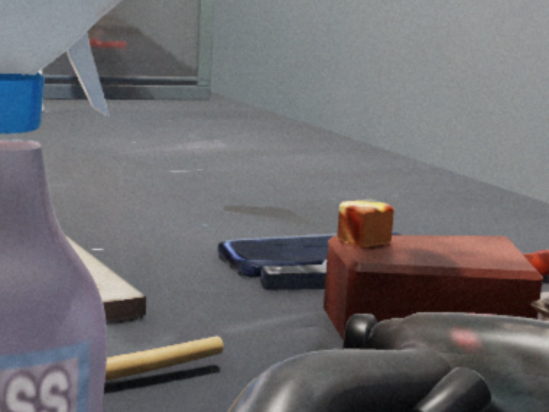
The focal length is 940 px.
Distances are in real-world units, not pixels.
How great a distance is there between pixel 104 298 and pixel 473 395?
0.769 feet

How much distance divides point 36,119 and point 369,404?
0.565ft

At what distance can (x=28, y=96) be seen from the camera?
13.13 inches

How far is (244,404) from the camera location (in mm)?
361

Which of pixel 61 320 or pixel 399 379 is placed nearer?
pixel 61 320

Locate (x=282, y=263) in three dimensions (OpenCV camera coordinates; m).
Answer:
(0.005, 0.040, 0.652)

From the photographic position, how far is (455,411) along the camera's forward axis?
399mm

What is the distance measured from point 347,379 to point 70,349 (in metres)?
0.111

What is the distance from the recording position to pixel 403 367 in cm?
40.5

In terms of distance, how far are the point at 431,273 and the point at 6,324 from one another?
263 millimetres

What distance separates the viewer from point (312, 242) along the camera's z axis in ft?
2.323

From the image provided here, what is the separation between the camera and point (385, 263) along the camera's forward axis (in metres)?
0.532

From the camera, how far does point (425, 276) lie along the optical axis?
0.530 metres

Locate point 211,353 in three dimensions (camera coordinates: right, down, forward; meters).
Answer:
(-0.033, 0.077, 0.489)

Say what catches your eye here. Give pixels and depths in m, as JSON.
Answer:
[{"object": "small thin paintbrush", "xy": [153, 363], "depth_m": 0.472}]

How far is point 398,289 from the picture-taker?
0.532m
